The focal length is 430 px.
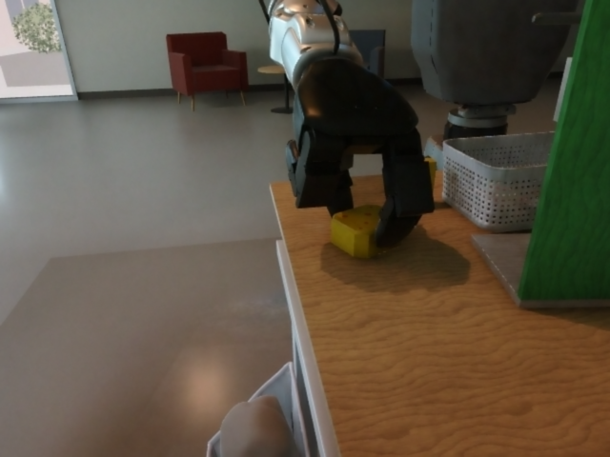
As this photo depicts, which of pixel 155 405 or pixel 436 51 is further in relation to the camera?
pixel 155 405

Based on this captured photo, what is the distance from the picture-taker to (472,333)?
262mm

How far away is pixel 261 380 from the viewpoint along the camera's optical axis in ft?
4.114

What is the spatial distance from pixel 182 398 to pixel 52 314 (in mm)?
687

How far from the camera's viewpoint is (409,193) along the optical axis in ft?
0.959

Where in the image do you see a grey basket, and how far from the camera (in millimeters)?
[513,175], 355 millimeters

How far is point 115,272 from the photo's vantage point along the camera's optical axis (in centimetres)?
180.7

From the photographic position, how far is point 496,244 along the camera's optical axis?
349mm

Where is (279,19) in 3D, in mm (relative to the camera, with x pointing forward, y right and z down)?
(379, -22, -183)

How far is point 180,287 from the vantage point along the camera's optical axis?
1701 mm

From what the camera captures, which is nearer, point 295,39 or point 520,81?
point 295,39

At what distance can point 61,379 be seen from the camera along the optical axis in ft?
4.176

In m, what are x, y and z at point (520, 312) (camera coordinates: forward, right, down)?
(0.280, 0.139, 0.054)

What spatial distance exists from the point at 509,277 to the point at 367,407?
0.504ft

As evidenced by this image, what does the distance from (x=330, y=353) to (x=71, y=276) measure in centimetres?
182.7

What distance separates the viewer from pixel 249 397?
3.931ft

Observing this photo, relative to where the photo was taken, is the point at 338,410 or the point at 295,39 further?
the point at 295,39

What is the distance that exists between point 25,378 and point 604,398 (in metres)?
1.485
